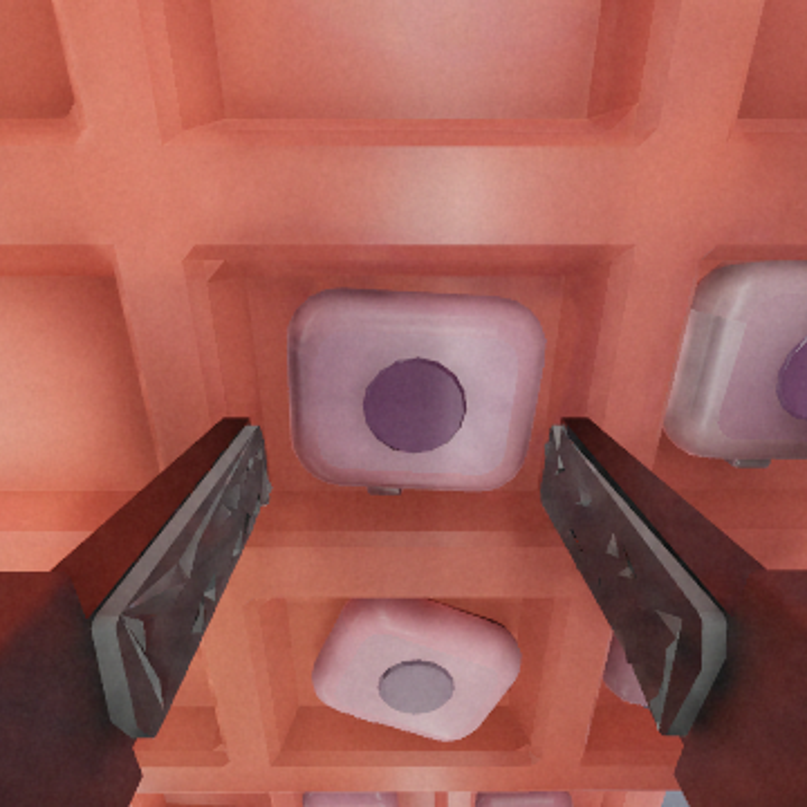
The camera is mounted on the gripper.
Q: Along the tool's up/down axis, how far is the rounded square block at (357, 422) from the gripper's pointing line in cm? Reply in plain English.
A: You need 0.5 cm up.
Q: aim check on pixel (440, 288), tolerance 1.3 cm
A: no
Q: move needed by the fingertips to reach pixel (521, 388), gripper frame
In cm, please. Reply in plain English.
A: Shift 2.0 cm right, 1.1 cm up and 0.7 cm forward.
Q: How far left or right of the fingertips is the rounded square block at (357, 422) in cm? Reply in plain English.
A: Roughly 0.9 cm left.
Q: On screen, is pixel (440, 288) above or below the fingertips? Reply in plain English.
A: In the image, pixel (440, 288) is above the fingertips.
